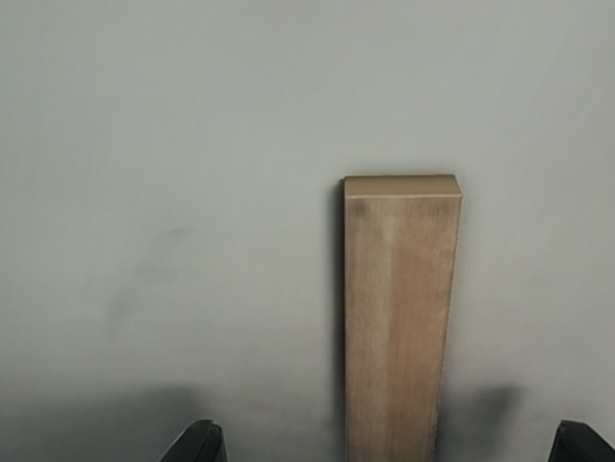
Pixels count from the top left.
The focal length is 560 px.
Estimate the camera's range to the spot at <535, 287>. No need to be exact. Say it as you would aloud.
ten centimetres
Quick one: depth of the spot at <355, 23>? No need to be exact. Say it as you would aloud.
eight centimetres
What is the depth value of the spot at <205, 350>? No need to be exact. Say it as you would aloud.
eleven centimetres
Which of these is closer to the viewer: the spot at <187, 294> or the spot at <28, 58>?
the spot at <28, 58>
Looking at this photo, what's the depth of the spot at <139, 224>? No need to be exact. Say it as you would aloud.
ten centimetres
